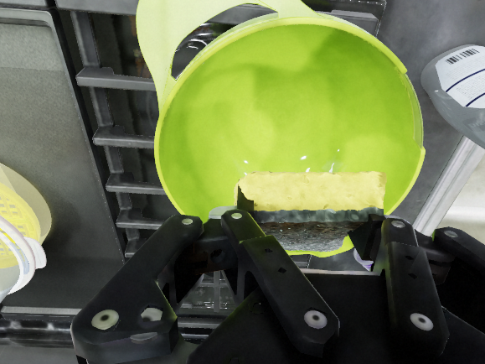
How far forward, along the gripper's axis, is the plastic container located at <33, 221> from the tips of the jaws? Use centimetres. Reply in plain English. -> Ignoring sideways offset, the plastic container is ahead of the fingertips along the gripper's axis by 14.8cm.
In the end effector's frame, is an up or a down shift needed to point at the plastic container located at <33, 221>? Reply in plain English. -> To aim directly at the plastic container located at <33, 221>, the end effector must shift, in its own frame, down.
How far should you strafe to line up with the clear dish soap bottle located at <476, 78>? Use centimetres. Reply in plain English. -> In the left-right direction, the clear dish soap bottle located at <476, 78> is displaced from the claw by 19.1cm to the right.
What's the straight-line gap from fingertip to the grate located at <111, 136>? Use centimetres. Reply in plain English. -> The gap from the gripper tips to the grate located at <111, 136> is around 22.2cm.
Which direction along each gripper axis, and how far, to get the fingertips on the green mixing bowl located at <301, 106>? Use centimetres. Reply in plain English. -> In the end effector's own frame, reaching the green mixing bowl located at <301, 106> takes a move of 2.3cm to the right, 2.7cm up and 13.0cm forward.
